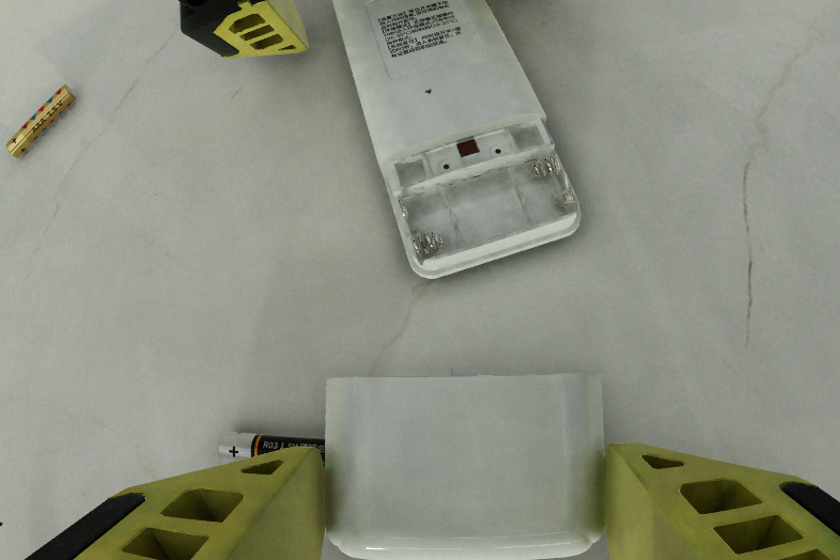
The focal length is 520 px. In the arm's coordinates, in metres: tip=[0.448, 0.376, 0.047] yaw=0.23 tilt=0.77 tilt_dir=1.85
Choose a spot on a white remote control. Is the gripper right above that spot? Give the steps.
White remote control: pixel (495, 140)
Where the gripper would land: (471, 454)
Error right in the picture ≈ 0.010 m
Error up in the picture ≈ 0.090 m
Picture right, in the arm's axes = (cos(yaw), sin(yaw)) = (cos(0.23), sin(0.23)) = (0.974, 0.228)
Picture up, in the arm's axes = (-sin(yaw), cos(yaw)) = (-0.228, 0.974)
Move = error right * picture right + error up * picture up = 0.010 * (0.974, 0.228) + 0.090 * (-0.228, 0.974) = (-0.011, 0.090) m
Goal = tip + move = (0.448, 0.376) + (-0.011, 0.090) = (0.437, 0.466) m
Distance to move = sqrt((-0.011)^2 + 0.090^2) = 0.091 m
Lined up (within 0.02 m)? 0.091 >= 0.02, so no
